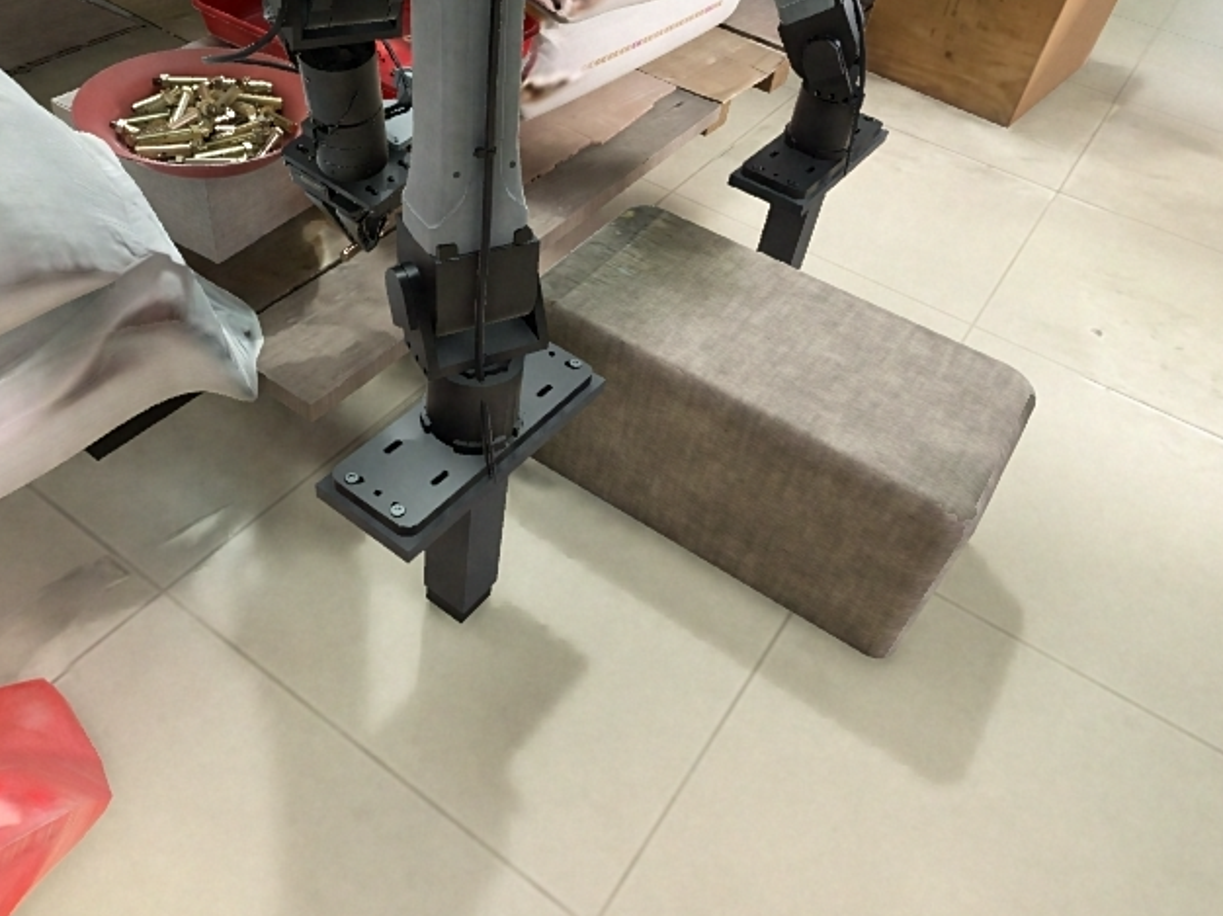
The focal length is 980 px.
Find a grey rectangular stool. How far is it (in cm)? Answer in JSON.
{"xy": [882, 465], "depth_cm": 70.2}
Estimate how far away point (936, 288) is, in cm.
119.7
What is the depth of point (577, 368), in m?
0.706
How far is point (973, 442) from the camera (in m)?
0.730
